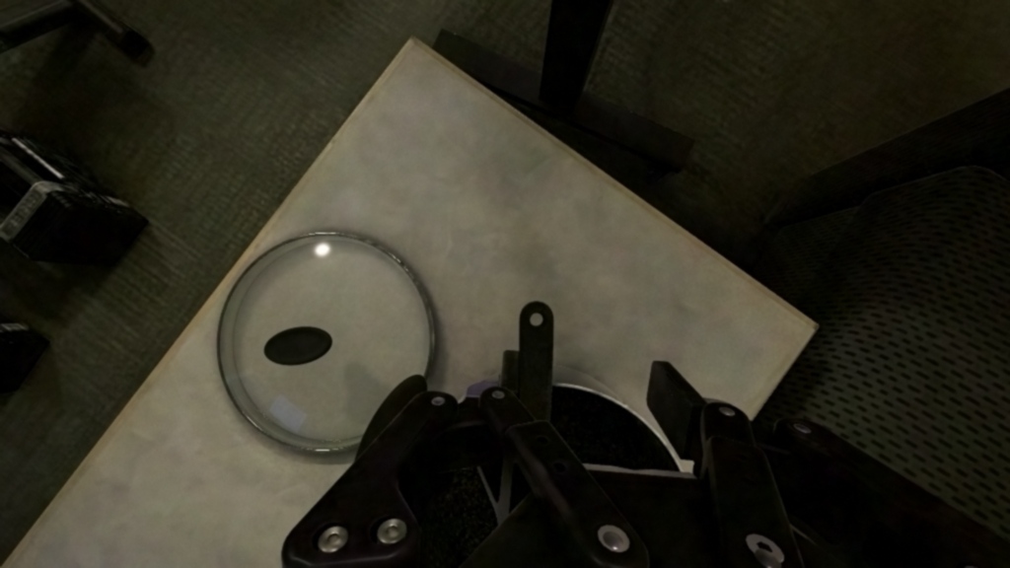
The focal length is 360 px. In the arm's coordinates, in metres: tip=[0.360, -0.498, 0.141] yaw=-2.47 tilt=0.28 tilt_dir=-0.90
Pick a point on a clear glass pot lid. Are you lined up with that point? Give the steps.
Clear glass pot lid: pixel (310, 388)
Spot straight below the gripper: (542, 331)
Offset right in the picture ≈ -0.232 m
Offset up in the picture ≈ -0.071 m
Picture right, in the arm's axes = (cos(yaw), sin(yaw)) = (cos(-2.47), sin(-2.47)) = (-0.783, -0.622)
Picture up, in the arm's axes = (-sin(yaw), cos(yaw)) = (0.622, -0.783)
Move = offset right × picture right + offset up × picture up = -0.232 × (-0.783, -0.622) + (-0.071) × (0.622, -0.783) = (0.137, 0.200) m
Target = tip + move = (0.360, -0.498) + (0.137, 0.200) = (0.497, -0.298) m
Distance to move = √(0.137² + 0.200²) = 0.242 m
Lined up (within 0.02 m)? 0.242 ≥ 0.02, so no
